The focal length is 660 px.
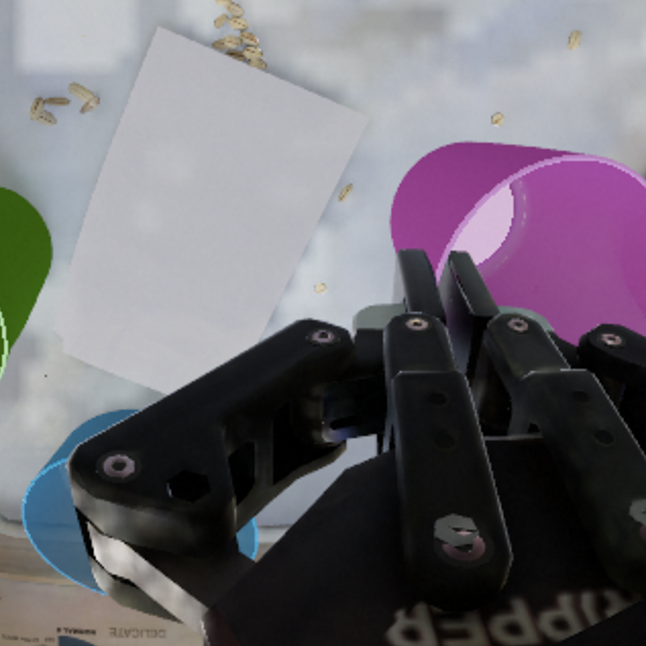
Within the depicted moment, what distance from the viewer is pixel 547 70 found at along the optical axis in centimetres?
27.1

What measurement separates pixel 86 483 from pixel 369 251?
0.761 ft

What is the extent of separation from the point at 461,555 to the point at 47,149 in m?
0.258

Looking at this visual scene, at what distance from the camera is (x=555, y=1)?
257mm

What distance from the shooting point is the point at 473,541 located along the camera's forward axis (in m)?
0.074

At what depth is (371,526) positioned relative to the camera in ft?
0.277

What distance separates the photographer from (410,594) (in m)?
0.074

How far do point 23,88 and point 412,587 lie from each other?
0.262 meters

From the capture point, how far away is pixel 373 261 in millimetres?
305

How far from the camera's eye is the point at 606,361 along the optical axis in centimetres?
11.8

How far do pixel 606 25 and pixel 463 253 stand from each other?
0.184 metres

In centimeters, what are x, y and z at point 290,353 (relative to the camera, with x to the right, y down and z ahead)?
(-0.6, 0.5, 11.5)

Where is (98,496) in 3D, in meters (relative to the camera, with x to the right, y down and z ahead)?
(-0.029, 0.024, 0.082)

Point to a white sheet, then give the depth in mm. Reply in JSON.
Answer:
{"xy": [174, 206], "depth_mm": 282}

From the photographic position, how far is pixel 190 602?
80 millimetres
